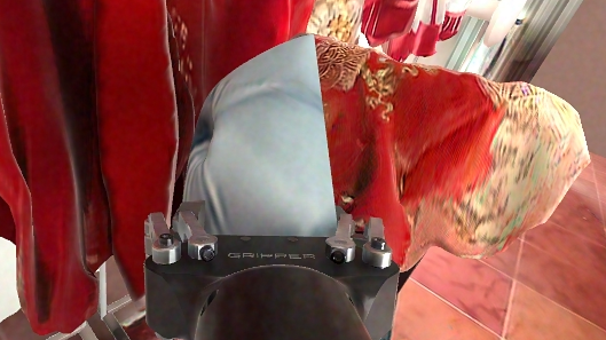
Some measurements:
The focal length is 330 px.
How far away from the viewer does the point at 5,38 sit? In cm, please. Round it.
21
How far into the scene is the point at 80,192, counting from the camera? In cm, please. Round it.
34
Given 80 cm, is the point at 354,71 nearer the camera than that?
Yes.
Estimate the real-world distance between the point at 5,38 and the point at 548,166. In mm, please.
577
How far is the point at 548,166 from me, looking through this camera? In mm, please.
464
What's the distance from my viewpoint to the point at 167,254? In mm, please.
109
